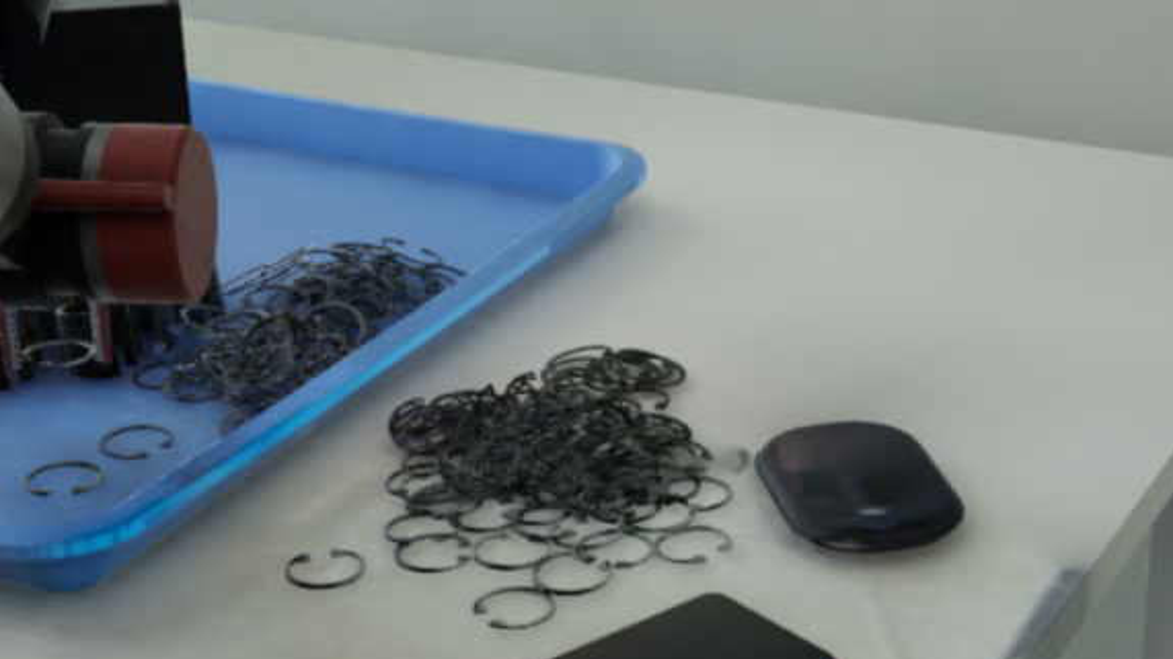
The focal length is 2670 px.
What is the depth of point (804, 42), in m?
1.773
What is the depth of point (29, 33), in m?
0.993
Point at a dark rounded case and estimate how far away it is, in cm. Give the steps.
Position in the image: (830, 483)
Opposite edges: (766, 487), (953, 487)
Apparent span = 953 - 766 = 187 px
Physical span: about 8.5 cm
Distance = focal length * physical span / apparent span = 2670 * 8.5 / 187 = 121.4 cm
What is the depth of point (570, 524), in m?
1.203
